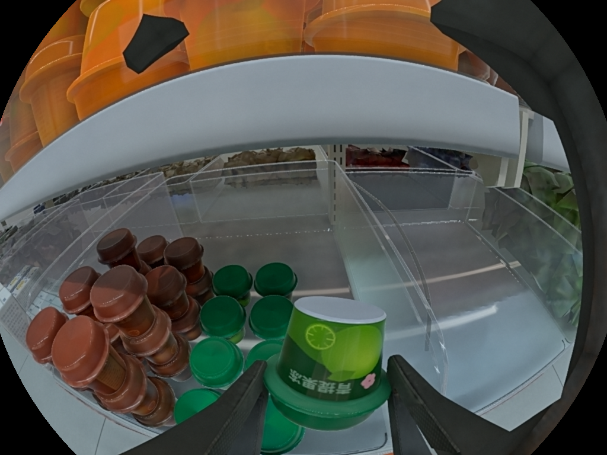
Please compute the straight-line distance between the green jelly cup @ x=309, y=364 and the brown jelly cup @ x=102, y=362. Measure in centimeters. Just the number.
13.8
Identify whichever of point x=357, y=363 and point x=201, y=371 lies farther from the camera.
point x=201, y=371
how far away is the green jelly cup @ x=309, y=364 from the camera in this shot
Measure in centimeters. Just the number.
6.9
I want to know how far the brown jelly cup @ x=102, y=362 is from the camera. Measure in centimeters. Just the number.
8.1
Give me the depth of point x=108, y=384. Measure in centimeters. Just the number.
8.4
